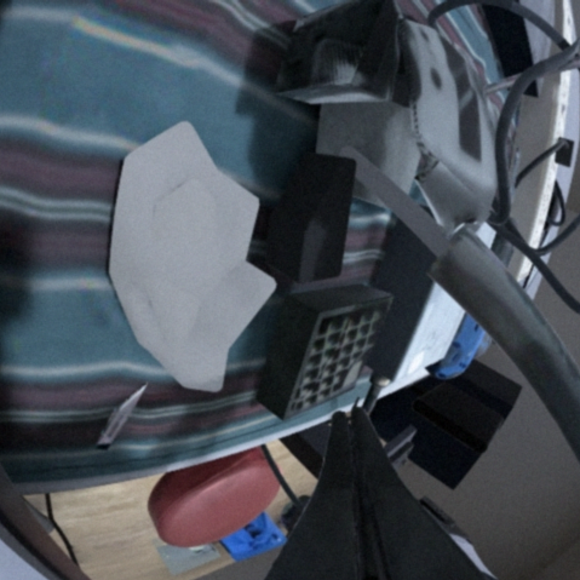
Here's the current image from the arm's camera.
Is the coiled dark grey cable at x=505, y=120 still farther away than 0.054 metres along the line the tool tip is pointing? Write 1 for yes and 0 for no. -> 0
Is the flat white sheet at x=194, y=299 still farther away than 0.04 metres along the line the tool tip is pointing? Write 1 for yes and 0 for no. -> 0
Is the black grid block at x=316, y=371 still farther away than 0.07 metres along the line the tool tip is pointing? Write 1 for yes and 0 for no. -> 0
Is the point at x=196, y=145 still farther away than 0.05 metres along the line the tool tip is pointing? Write 1 for yes and 0 for no. -> 0
